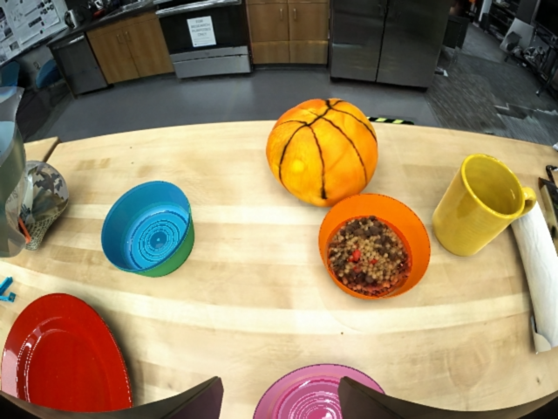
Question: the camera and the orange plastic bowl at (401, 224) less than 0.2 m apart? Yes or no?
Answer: no

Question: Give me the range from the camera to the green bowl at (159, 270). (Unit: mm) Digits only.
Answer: 277

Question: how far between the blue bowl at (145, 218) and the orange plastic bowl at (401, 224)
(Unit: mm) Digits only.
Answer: 328

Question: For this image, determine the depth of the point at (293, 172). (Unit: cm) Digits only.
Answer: 29.3

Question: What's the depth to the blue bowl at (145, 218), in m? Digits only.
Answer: 0.344

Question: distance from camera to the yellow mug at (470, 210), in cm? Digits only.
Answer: 23.2

